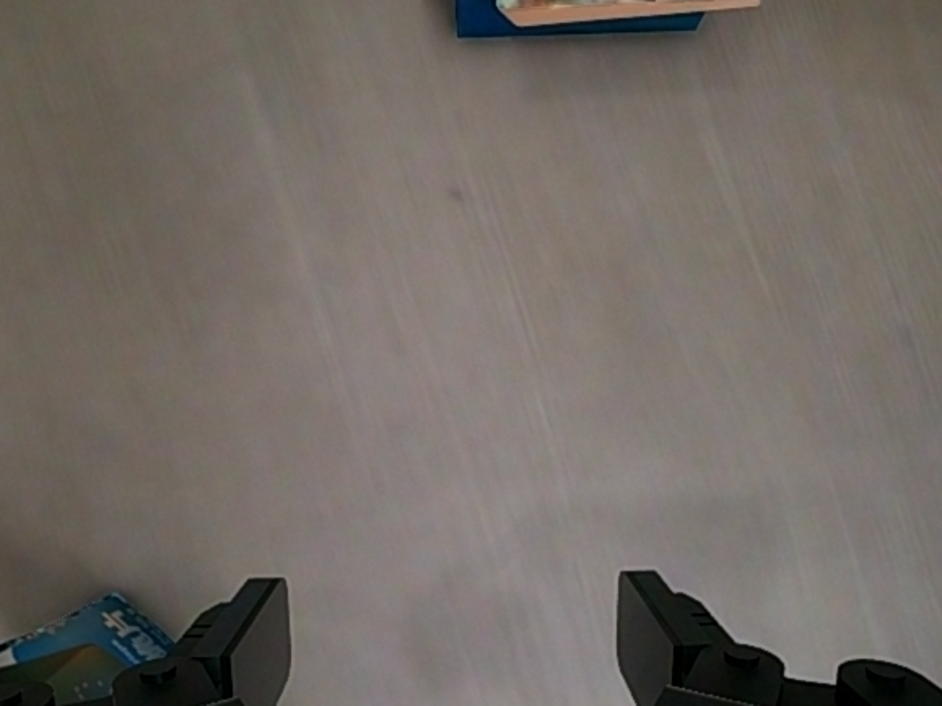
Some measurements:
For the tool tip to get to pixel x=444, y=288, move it 3mm to the left, 72mm up and 186mm forward.
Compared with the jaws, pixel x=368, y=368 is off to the left.
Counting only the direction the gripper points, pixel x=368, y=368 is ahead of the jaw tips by 180mm.
